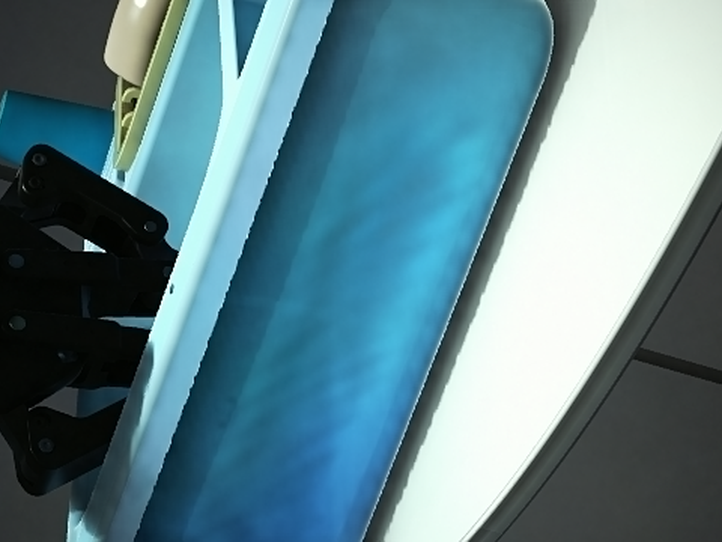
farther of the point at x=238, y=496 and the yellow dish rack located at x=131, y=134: The yellow dish rack located at x=131, y=134.
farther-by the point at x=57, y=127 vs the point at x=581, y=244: 39cm.
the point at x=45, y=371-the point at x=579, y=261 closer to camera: The point at x=579, y=261.
